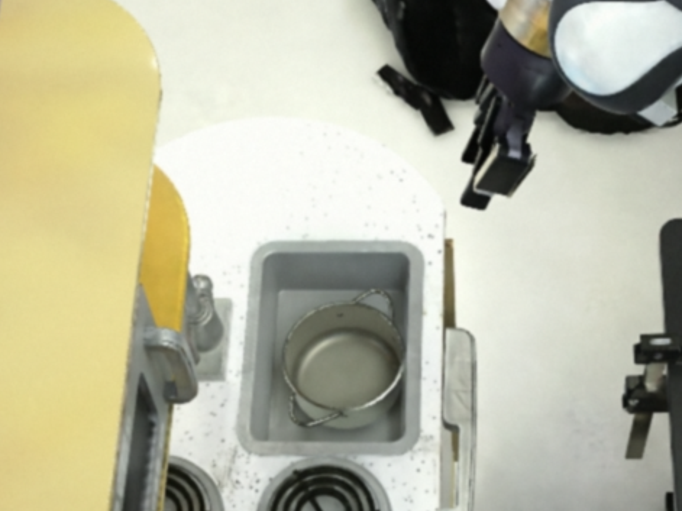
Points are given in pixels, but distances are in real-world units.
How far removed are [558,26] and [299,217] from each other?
0.793 metres

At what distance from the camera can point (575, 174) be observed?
2552 mm

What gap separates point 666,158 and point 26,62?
131.9cm

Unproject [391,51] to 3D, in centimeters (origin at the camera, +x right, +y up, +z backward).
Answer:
(8.0, 32.1, -269.8)

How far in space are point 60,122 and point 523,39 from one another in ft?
1.374

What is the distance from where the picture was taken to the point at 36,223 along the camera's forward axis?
4.548 feet

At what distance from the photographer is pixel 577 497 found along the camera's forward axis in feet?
7.493

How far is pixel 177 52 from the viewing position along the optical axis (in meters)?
2.730

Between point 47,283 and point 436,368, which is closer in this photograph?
point 47,283

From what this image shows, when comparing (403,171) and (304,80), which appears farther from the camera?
(304,80)

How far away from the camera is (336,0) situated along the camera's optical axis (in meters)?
2.760

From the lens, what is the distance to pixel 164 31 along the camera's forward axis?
275.5 centimetres

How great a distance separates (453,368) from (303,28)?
98.0cm

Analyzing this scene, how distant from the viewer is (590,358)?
2.390 m

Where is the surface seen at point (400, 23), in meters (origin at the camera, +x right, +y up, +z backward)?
(0.089, 0.347, -2.565)

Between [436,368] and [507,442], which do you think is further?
[507,442]

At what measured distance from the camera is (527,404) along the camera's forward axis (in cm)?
236.1

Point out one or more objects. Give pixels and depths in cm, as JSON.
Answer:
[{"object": "silver pot", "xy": [338, 342], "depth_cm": 186.1}]
